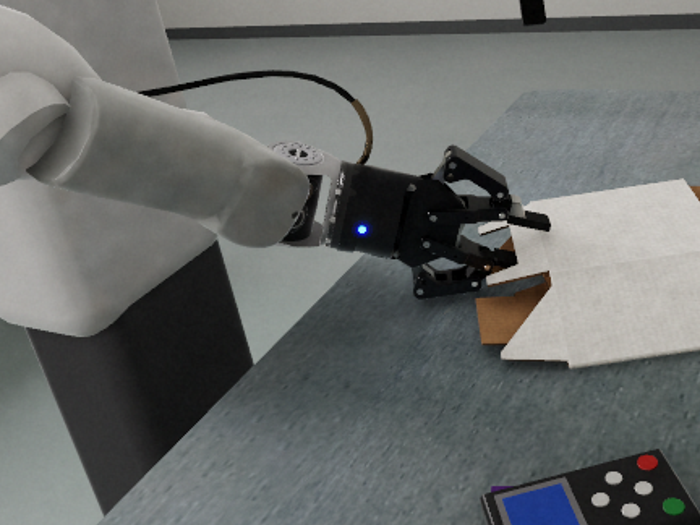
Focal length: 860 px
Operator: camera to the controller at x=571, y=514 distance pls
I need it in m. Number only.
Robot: 0.486
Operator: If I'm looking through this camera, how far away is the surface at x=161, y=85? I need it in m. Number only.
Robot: 0.831
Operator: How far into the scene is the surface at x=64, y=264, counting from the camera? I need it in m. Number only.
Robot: 0.784
